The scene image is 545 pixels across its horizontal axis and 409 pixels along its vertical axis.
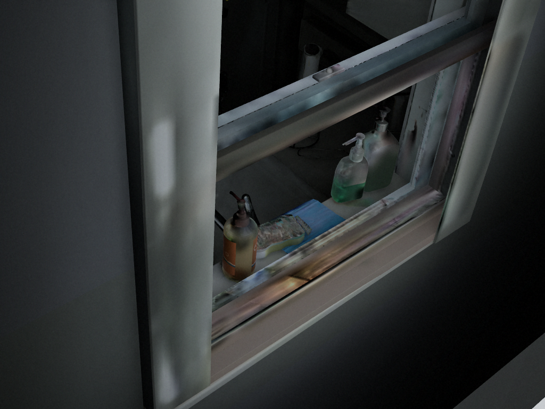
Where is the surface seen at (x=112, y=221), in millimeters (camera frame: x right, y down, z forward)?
(-202, 22, 1039)

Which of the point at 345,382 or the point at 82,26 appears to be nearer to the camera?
the point at 82,26

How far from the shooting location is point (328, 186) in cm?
217.0

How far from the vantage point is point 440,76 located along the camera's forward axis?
1.520m

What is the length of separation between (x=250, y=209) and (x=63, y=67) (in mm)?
1017

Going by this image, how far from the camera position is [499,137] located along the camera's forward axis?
5.605 ft

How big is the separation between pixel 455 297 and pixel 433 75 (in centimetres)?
72.1

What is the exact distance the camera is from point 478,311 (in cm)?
231.7

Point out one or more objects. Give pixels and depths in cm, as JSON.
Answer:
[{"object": "sponge", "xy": [290, 231], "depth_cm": 163.2}, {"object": "small clear soap bottle", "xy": [355, 178], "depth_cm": 170.2}]

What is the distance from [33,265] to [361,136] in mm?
822

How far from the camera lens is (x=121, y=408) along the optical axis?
1317 mm

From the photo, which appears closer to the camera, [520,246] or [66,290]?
[66,290]

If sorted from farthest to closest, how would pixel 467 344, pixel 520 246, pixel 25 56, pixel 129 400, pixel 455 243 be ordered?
pixel 467 344 → pixel 520 246 → pixel 455 243 → pixel 129 400 → pixel 25 56

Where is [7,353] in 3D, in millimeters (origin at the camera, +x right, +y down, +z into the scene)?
(-338, 191, 1051)

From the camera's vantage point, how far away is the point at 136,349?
49.12 inches

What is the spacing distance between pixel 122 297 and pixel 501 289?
1.478 m

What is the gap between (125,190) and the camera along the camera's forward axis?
1.022m

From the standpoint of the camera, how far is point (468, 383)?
8.893 feet
